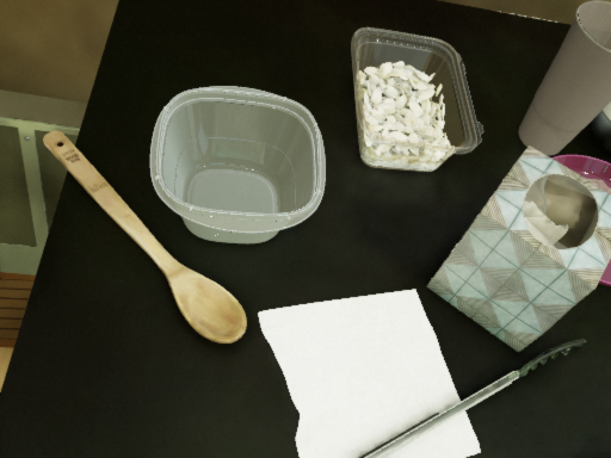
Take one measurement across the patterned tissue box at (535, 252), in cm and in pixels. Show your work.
Physical span ≈ 17.1 cm
Opposite edges: (482, 326), (588, 180)
Apparent span = √((588 − 482)² + (326 − 180)²) = 180 px
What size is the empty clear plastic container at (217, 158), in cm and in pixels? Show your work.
Physical span ≈ 16.0 cm
Opposite edges: (150, 164), (325, 164)
Apparent span = 325 − 150 = 175 px
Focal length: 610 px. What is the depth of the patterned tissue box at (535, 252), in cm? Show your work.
Depth = focal length × physical span / apparent span = 610 × 17.1 / 180 = 58.0 cm
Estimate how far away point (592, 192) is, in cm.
55.6
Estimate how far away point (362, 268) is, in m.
0.622
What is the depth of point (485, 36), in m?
0.895
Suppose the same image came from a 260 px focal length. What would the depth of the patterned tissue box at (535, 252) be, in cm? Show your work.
Depth = focal length × physical span / apparent span = 260 × 17.1 / 180 = 24.7 cm
